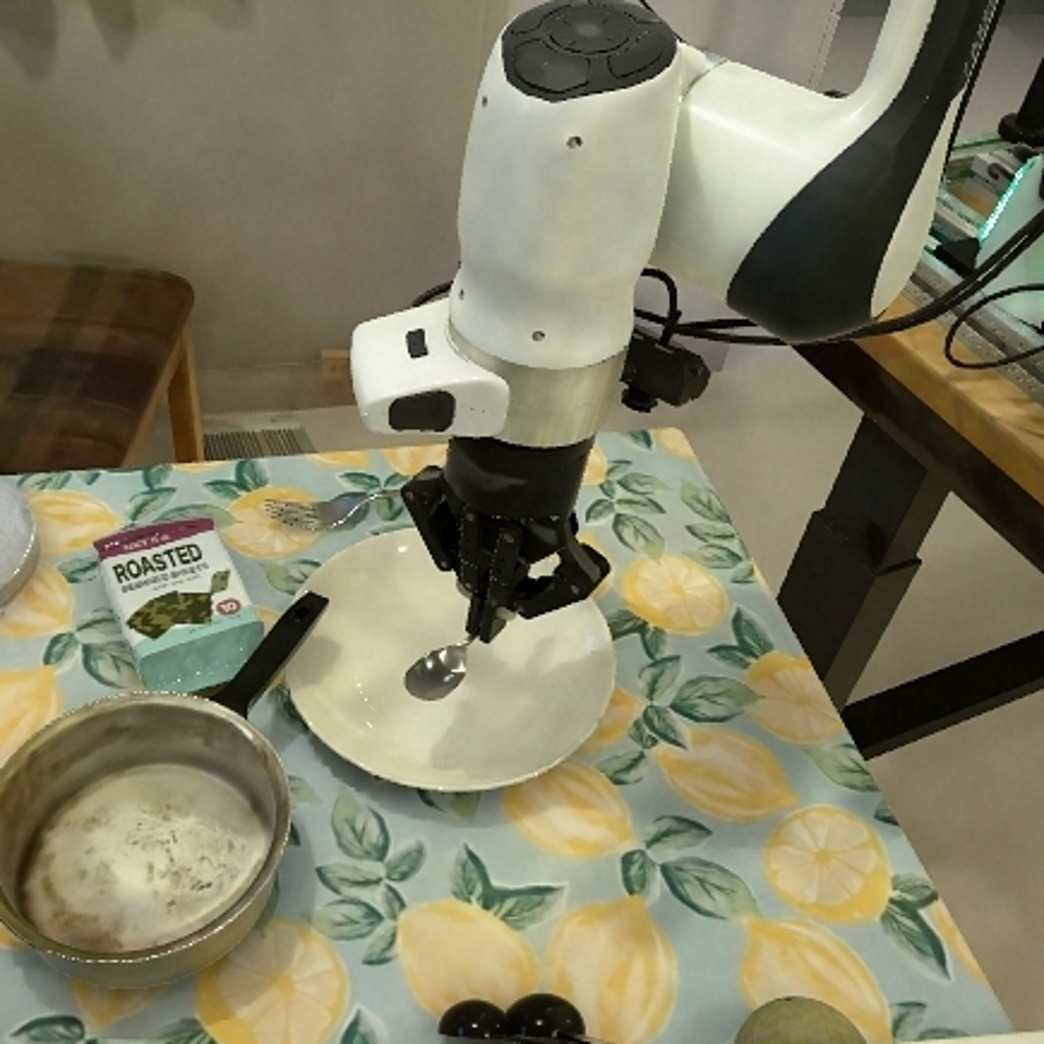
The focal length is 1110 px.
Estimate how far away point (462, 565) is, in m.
0.651
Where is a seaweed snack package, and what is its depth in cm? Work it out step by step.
Position in the image: (171, 586)
Opposite edges: (120, 626), (240, 578)
Apparent size = sqrt((240 - 120)^2 + (626 - 578)^2) = 129 px
Real size ≈ 8.2 cm
Distance from the camera = focal length * real size / apparent size = 1110 * 8.2 / 129 = 70.6 cm
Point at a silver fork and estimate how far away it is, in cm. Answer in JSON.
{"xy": [325, 519], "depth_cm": 83.2}
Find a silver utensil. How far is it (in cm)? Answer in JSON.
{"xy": [428, 670], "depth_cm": 66.1}
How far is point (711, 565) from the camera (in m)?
0.835
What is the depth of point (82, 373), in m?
1.416
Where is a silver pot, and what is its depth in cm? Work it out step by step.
Position in the image: (164, 836)
Opposite edges: (129, 693), (247, 931)
Apparent size = sqrt((247 - 129)^2 + (931 - 693)^2) = 266 px
Real size ≈ 15.2 cm
Distance from the camera = focal length * real size / apparent size = 1110 * 15.2 / 266 = 63.4 cm
